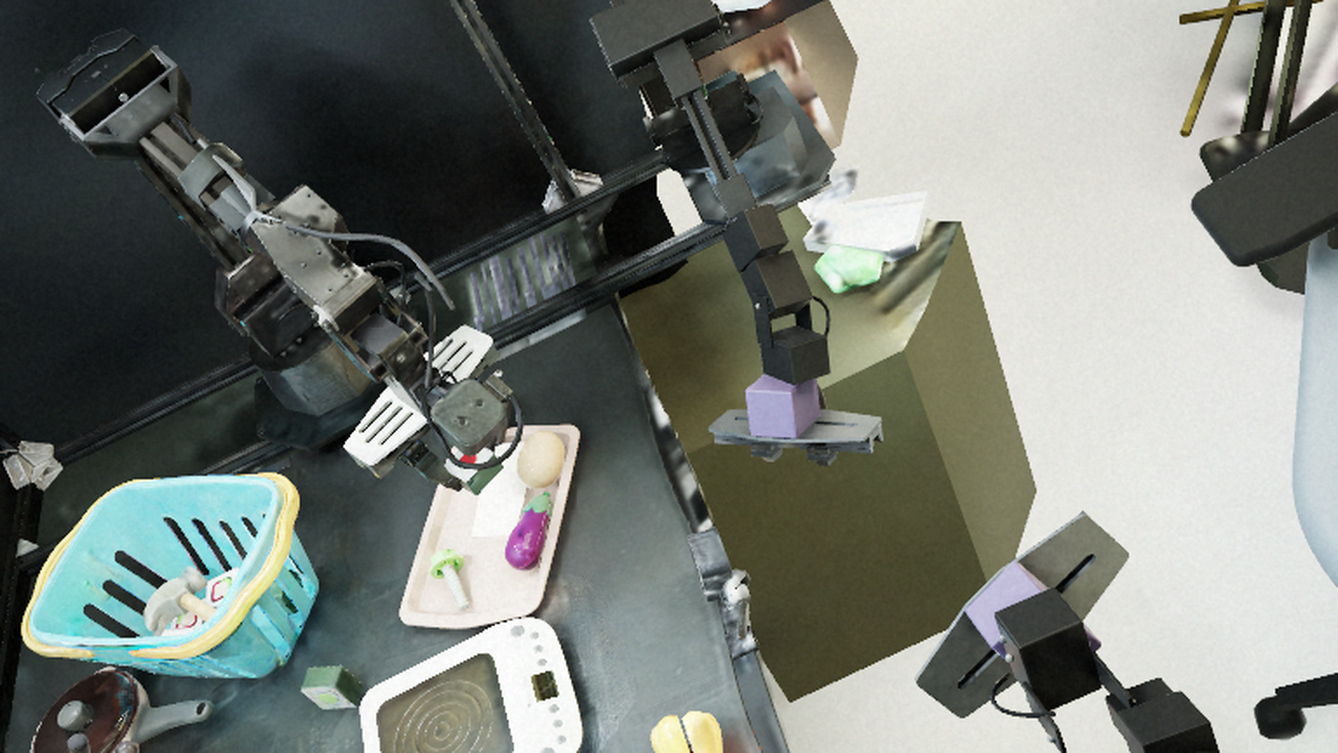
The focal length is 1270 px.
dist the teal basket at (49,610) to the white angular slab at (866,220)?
1.00 m
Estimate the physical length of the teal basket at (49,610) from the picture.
0.27 m
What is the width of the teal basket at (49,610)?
0.19 m
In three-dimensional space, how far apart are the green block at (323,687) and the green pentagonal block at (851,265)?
0.78 m
